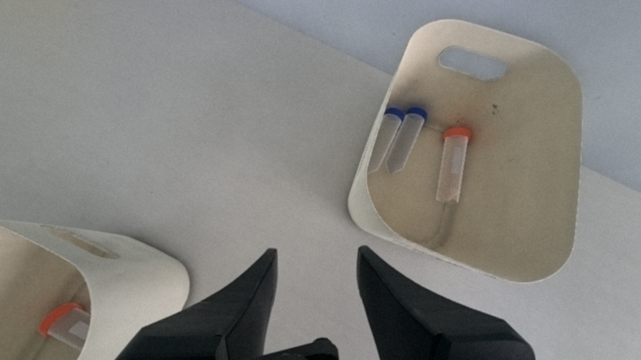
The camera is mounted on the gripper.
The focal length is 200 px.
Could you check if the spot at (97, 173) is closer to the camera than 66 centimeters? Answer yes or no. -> yes
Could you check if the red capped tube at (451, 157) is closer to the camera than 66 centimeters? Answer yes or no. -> yes
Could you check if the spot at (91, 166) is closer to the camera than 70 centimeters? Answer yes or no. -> yes
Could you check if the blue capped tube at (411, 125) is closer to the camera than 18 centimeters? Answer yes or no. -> no
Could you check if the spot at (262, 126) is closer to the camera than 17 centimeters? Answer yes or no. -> no
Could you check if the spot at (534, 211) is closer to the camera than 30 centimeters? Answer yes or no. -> yes
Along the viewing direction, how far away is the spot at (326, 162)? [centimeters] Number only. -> 33.5
